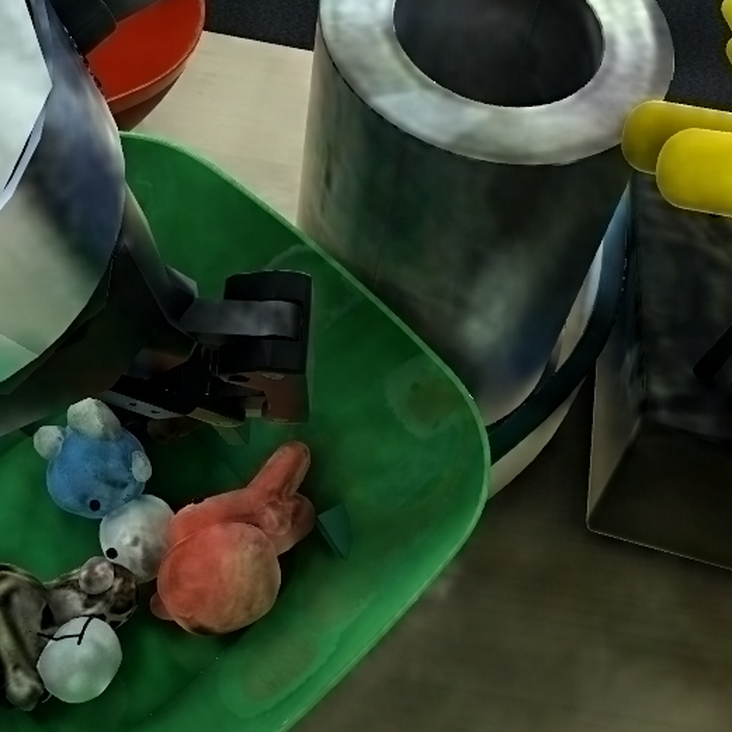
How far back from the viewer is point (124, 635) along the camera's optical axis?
41.4 cm

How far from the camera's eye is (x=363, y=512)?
16.51 inches

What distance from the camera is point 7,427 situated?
11.46 inches

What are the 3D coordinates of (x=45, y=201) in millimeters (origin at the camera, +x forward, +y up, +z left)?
(212, 27, 53)

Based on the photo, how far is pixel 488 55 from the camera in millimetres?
418

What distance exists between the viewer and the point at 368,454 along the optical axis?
0.418 m

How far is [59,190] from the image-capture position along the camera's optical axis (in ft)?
0.707

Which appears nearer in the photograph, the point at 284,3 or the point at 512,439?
the point at 512,439

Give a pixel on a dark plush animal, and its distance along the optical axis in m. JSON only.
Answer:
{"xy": [14, 665], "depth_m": 0.374}

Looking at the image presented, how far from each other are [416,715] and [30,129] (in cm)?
27.2

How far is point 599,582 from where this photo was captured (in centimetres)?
44.8

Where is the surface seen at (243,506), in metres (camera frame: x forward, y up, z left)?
(0.411, -0.046, 0.040)

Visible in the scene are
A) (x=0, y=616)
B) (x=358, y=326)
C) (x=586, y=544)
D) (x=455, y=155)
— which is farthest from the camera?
(x=586, y=544)

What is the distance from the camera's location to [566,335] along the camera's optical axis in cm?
49.5

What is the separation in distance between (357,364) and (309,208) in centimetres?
5.3

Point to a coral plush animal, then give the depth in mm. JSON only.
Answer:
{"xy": [239, 548], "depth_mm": 394}

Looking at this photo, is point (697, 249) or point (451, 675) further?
point (697, 249)

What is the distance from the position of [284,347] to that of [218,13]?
5.190ft
